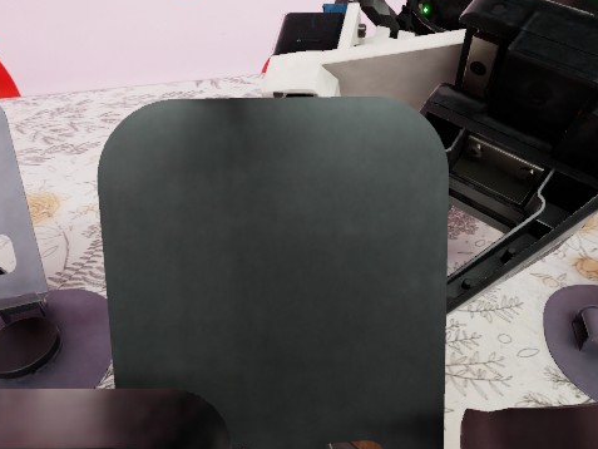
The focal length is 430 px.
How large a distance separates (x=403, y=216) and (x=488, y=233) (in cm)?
21.3

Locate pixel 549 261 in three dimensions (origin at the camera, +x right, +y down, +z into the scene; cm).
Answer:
(14.6, 2.2, 25.4)

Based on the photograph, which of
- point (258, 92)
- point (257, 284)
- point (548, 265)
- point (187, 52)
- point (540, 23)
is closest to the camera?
point (257, 284)

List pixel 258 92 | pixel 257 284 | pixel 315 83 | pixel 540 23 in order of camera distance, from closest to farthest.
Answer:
pixel 257 284
pixel 540 23
pixel 315 83
pixel 258 92

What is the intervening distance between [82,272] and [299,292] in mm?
204

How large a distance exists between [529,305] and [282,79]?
170 mm

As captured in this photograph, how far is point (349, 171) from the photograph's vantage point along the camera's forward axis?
8.5cm

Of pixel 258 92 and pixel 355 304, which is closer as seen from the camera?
pixel 355 304

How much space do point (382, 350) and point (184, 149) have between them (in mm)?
56

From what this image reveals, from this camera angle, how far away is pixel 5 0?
457 millimetres

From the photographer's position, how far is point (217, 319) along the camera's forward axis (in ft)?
0.28

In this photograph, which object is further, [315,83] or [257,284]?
[315,83]

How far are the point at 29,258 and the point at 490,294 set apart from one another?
22.0 centimetres

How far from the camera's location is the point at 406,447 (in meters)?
0.09

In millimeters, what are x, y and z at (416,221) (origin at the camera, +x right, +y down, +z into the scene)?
(24, 0, 87)

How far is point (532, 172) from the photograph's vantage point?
0.14 metres

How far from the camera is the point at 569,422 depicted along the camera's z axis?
0.06 m

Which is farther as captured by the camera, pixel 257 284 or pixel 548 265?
pixel 548 265

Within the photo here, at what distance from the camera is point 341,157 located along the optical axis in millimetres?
85

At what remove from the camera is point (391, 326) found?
3.47 inches

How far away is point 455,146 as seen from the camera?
0.498 feet

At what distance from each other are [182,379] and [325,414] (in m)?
0.03

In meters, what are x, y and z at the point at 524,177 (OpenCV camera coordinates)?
(0.076, -0.015, 0.148)
